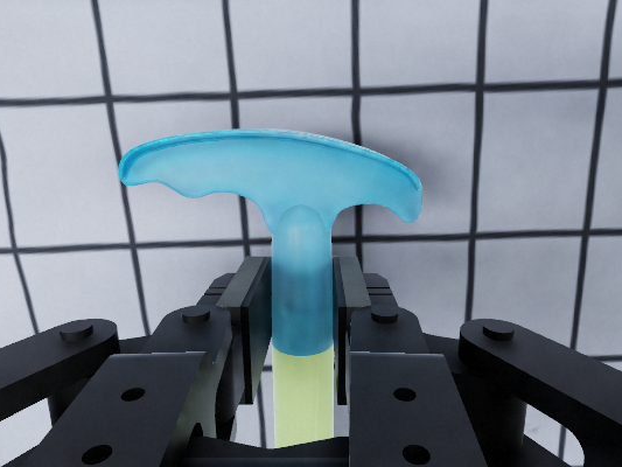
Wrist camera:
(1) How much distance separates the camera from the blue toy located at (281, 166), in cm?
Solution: 10.8 cm or so.
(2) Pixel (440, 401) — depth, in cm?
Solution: The camera is 4.7 cm from pixel (440, 401).
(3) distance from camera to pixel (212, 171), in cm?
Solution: Around 10.9 cm.
